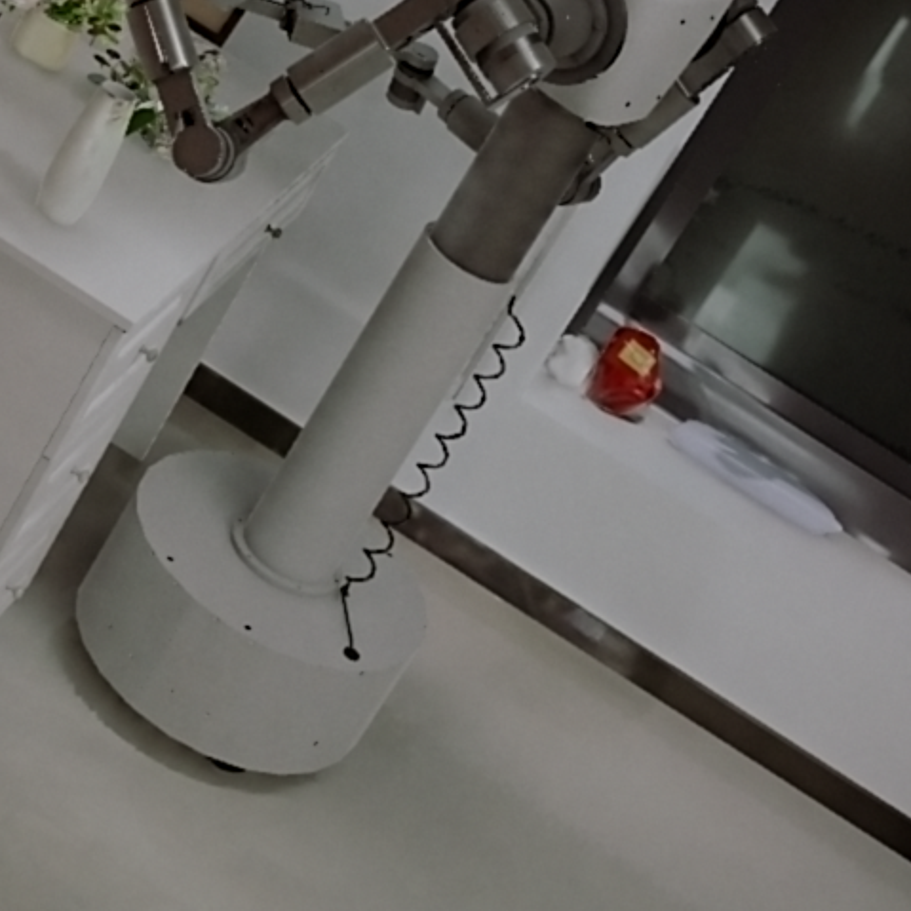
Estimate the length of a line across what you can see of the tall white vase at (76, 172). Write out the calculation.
Actual size: about 21.0 cm
Edge pixels: (51, 222), (121, 83)
Size in pixels = sqrt((121 - 51)^2 + (222 - 83)^2) = 156 px
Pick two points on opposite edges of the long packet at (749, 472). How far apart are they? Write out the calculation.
Actual size: about 37.3 cm
Edge pixels: (676, 426), (840, 531)
Size in pixels = sqrt((840 - 676)^2 + (531 - 426)^2) = 195 px
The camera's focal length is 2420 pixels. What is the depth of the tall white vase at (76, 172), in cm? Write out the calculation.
Depth = focal length * actual size / size in pixels = 2420 * 21.0 / 156 = 325.8 cm
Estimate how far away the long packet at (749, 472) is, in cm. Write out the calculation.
Depth = focal length * actual size / size in pixels = 2420 * 37.3 / 195 = 462.9 cm
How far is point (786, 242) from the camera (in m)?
4.645
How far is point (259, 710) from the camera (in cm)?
360.8
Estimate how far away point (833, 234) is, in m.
4.619
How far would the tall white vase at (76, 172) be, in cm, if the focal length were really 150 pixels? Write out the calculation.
Depth = focal length * actual size / size in pixels = 150 * 21.0 / 156 = 20.2 cm
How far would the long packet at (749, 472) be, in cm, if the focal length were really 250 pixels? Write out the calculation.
Depth = focal length * actual size / size in pixels = 250 * 37.3 / 195 = 47.8 cm
